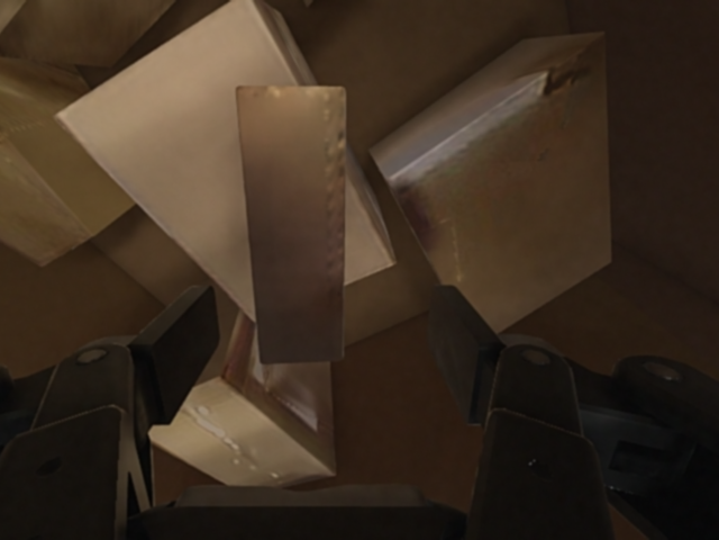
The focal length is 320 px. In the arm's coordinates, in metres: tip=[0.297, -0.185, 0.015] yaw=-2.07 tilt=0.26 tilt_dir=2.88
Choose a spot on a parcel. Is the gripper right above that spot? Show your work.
Parcel: at (308, 284)
Spot straight below the gripper: (321, 243)
Offset right in the image ≈ -0.006 m
Offset up in the image ≈ -0.019 m
Image right, in the arm's axes = (cos(yaw), sin(yaw)) = (cos(-2.07), sin(-2.07)) = (-0.479, -0.878)
Image up, in the arm's axes = (-sin(yaw), cos(yaw)) = (0.878, -0.479)
Move = offset right · image right + offset up · image up = -0.006 · (-0.479, -0.878) + (-0.019) · (0.878, -0.479) = (-0.014, 0.014) m
Target = tip + move = (0.297, -0.185) + (-0.014, 0.014) = (0.283, -0.171) m
Length of the move = √((-0.014)² + 0.014²) = 0.01980 m
Lined up (within 0.02 m)? 0.01980 < 0.02, so yes
